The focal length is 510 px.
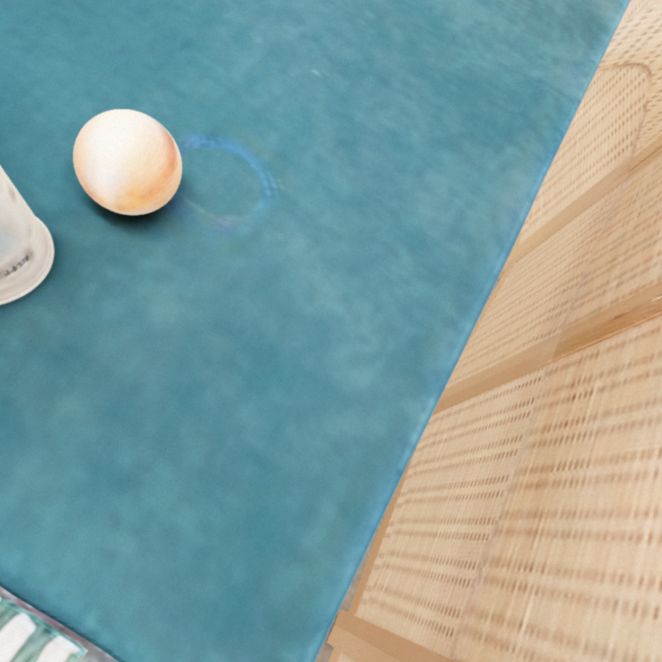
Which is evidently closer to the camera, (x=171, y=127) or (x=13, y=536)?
(x=13, y=536)

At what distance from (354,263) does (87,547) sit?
0.25 meters

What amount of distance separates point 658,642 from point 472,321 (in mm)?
275

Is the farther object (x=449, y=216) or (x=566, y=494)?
(x=566, y=494)

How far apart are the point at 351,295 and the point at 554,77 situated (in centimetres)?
35.8

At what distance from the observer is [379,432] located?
34.0 centimetres

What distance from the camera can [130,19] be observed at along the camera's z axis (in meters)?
0.40

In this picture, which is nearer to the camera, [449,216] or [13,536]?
[13,536]

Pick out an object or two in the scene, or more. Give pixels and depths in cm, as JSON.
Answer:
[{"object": "cream-orange ball", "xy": [113, 150], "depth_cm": 29.0}]

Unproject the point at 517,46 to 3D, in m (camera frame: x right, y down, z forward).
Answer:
(0.195, -0.298, 0.527)

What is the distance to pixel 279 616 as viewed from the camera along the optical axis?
0.943ft

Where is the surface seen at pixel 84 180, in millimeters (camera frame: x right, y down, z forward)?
(-147, -90, 301)

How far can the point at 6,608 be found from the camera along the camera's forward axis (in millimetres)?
242

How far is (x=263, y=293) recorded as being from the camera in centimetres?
35.1

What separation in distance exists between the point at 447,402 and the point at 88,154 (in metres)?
0.84

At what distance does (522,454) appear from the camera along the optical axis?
0.68 meters

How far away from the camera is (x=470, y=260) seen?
411 mm

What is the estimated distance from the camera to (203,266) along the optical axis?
346 millimetres
